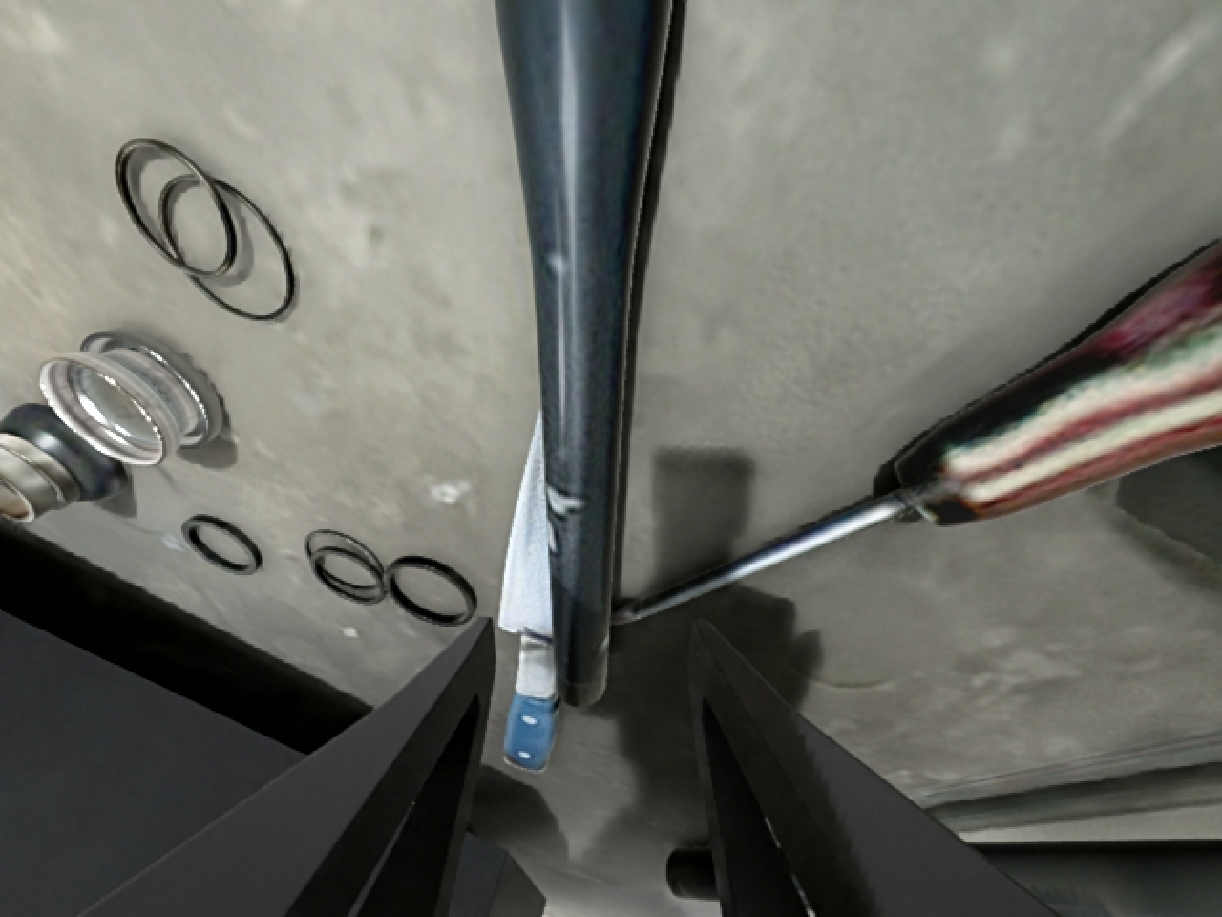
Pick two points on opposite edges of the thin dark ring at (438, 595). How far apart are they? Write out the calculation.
Real size: about 4.2 cm
Opposite edges: (386, 569), (474, 613)
Size in pixels = sqrt((474 - 386)^2 + (613 - 569)^2) = 98 px
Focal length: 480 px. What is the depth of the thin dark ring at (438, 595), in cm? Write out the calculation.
Depth = focal length * real size / size in pixels = 480 * 4.2 / 98 = 20.6 cm
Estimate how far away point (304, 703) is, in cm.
33.5
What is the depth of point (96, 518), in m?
0.25
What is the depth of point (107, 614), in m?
0.32
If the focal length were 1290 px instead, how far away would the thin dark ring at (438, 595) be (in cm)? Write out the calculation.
Depth = focal length * real size / size in pixels = 1290 * 4.2 / 98 = 55.3 cm
